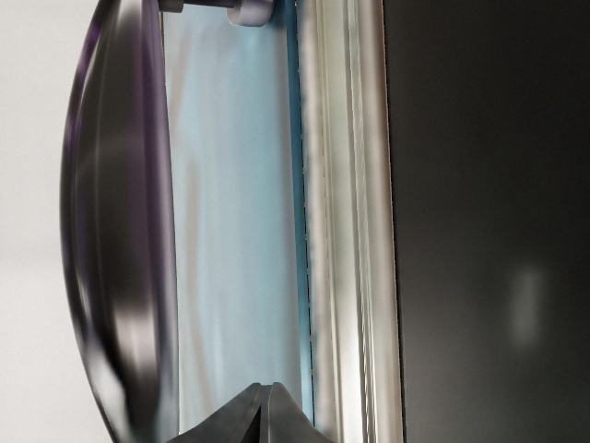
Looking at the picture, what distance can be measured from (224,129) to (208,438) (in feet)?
0.473

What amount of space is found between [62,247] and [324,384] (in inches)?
2.66

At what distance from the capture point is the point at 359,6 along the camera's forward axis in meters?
0.147

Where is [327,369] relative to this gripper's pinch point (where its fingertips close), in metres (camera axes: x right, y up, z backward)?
(0.013, -0.002, -0.031)

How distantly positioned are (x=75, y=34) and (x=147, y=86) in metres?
0.209

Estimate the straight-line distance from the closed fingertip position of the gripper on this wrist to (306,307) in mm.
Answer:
41

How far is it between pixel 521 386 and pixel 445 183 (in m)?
0.057

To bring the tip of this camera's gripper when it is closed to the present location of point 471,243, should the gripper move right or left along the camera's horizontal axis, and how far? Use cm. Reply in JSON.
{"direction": "right", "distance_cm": 5.0}

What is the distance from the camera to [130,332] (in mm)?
139

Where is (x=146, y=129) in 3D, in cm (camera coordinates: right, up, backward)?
(-3.4, 2.1, -14.1)

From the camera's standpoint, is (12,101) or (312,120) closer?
(312,120)

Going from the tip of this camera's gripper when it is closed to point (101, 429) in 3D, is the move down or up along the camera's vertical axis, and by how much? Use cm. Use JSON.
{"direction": "down", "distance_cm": 7.5}

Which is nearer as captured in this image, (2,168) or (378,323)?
(378,323)

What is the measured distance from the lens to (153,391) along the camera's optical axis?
0.141 m

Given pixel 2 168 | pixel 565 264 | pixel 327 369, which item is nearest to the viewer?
pixel 327 369

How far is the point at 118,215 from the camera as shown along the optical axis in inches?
5.42

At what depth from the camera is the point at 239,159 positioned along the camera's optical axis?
0.188 meters

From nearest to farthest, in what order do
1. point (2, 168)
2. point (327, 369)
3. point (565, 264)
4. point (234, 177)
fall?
point (327, 369) < point (565, 264) < point (234, 177) < point (2, 168)

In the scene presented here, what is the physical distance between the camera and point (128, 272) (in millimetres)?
138

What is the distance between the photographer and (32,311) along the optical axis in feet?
1.024

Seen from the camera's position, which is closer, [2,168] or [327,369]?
[327,369]

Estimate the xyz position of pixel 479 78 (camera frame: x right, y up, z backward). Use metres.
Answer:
(0.048, 0.037, -0.159)

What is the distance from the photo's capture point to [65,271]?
13.7 centimetres

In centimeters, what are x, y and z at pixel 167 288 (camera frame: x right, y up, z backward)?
(-3.0, -1.5, -14.3)

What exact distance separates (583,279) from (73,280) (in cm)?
13.2

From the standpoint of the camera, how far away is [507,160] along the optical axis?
0.162 meters

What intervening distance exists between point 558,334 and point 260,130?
0.098 m
